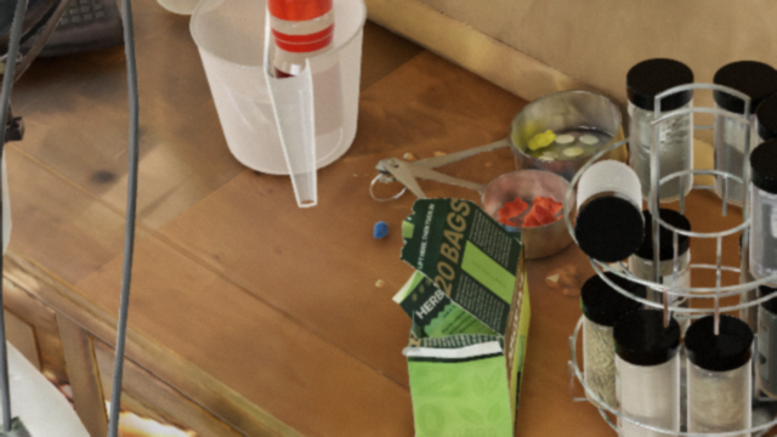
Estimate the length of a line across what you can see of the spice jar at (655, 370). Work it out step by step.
Actual size ≈ 4.2 cm
Edge pixels: (615, 370), (679, 370)
Size in the image = 679 - 615 = 64 px
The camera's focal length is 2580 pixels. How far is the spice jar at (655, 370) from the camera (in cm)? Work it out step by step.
Depth = focal length · actual size / size in the image = 2580 · 4.2 / 64 = 169.3 cm
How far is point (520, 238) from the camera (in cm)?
182.8
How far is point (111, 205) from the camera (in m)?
2.02
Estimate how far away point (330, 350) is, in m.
1.88
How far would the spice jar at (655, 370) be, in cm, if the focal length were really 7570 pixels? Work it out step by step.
Depth = focal length · actual size / size in the image = 7570 · 4.2 / 64 = 496.8 cm
